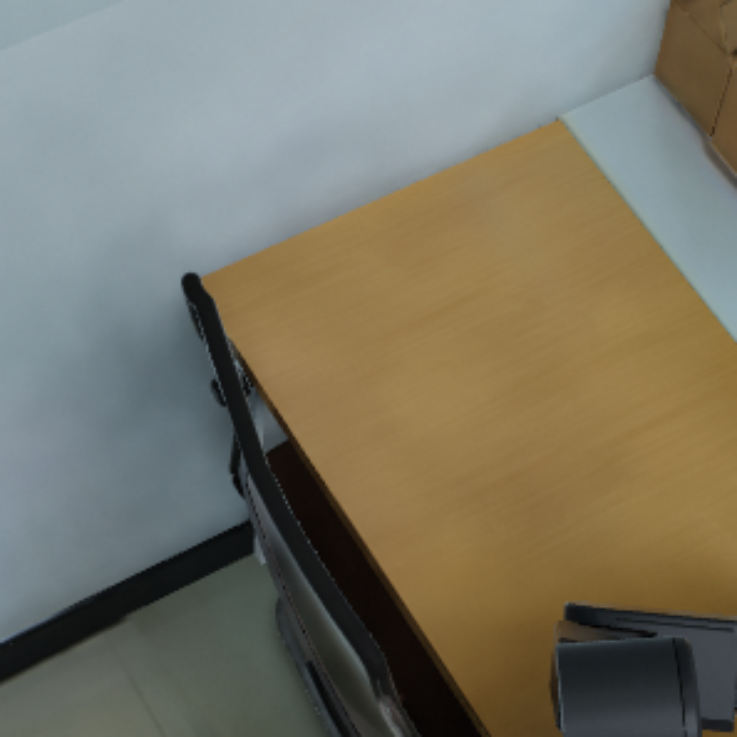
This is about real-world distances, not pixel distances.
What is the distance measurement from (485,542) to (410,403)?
0.189 meters

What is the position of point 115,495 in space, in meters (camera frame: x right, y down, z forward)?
(-0.327, 0.163, 2.816)

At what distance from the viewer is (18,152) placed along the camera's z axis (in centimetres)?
216.4

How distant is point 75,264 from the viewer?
7.761ft

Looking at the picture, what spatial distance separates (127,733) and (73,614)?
0.592 ft

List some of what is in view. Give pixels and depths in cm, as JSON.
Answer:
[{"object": "cardboard box", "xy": [728, 6], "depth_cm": 251.5}]

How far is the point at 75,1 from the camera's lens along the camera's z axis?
6.681ft

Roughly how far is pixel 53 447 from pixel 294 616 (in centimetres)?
35.8

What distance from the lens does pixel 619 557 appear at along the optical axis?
92.35 inches

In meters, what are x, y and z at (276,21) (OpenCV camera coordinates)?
(-0.093, -0.351, 2.224)

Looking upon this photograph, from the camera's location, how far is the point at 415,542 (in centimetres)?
234.3

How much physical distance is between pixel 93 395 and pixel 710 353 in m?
0.723

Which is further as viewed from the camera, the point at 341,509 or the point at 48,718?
the point at 48,718

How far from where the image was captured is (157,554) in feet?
9.888

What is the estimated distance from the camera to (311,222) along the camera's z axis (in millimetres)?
2556

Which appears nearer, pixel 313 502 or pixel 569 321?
pixel 569 321

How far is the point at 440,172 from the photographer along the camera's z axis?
261.2 centimetres

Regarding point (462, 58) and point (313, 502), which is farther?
point (313, 502)
